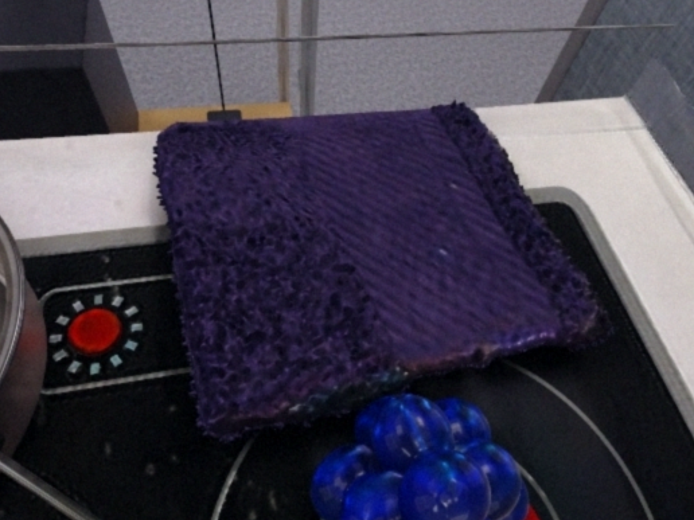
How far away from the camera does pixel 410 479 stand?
0.09 m

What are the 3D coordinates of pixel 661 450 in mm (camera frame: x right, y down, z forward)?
(84, 51, 129)

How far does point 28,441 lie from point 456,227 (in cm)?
12.0

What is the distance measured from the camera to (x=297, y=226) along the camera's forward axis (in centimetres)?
13.7

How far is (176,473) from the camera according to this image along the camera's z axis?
117mm

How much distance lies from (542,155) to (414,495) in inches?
5.65

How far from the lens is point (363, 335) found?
4.80 inches

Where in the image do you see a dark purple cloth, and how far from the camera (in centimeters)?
[379,276], 13.3 centimeters

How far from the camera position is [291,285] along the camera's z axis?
0.13 meters

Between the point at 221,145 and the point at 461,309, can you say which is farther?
the point at 221,145

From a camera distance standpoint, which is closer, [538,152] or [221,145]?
[221,145]

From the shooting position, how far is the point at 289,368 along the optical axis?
115 mm

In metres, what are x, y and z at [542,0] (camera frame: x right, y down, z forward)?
(0.569, -0.753, 1.423)

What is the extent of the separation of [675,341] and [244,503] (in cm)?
13.5

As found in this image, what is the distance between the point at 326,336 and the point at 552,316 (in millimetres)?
61

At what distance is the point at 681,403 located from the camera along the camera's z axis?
0.446 ft

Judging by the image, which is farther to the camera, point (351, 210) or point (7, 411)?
point (351, 210)

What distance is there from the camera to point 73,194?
0.523ft
